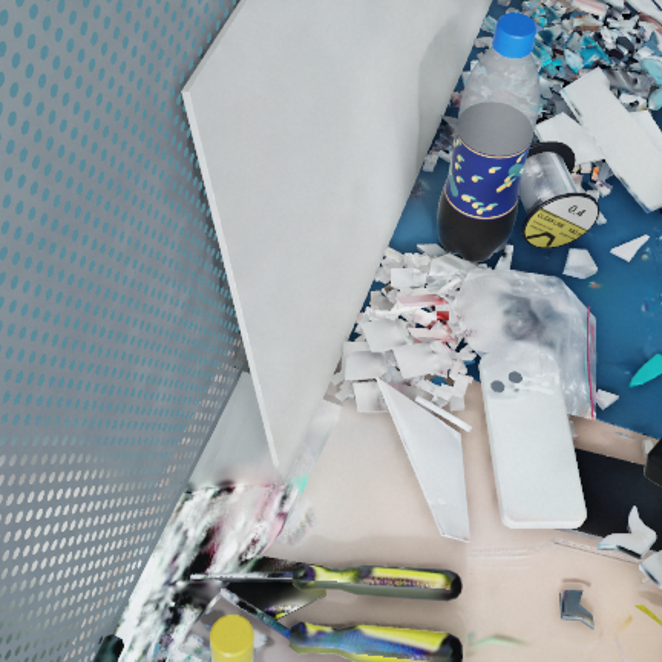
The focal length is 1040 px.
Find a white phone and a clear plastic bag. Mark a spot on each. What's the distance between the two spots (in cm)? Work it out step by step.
White phone: pixel (527, 408), depth: about 79.8 cm
Clear plastic bag: pixel (517, 331), depth: about 84.0 cm
Difference in the image plane: about 5.9 cm
Depth difference = 84.0 - 79.8 = 4.2 cm
Straight-line distance = sqrt(difference in the image plane^2 + depth difference^2) = sqrt(5.9^2 + 4.2^2) = 7.2 cm
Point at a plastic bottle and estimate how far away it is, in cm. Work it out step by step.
Pixel: (474, 203)
Edge pixels: (453, 148), (525, 163)
Apparent span = sqrt((525 - 453)^2 + (163 - 148)^2) = 74 px
Actual span: about 5.7 cm
Distance = focal length * actual span / apparent span = 1040 * 5.7 / 74 = 80.1 cm
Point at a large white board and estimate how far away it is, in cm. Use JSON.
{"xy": [262, 109], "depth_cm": 61.2}
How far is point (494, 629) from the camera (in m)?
0.721
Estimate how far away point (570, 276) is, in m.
0.900
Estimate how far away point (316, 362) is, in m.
0.788
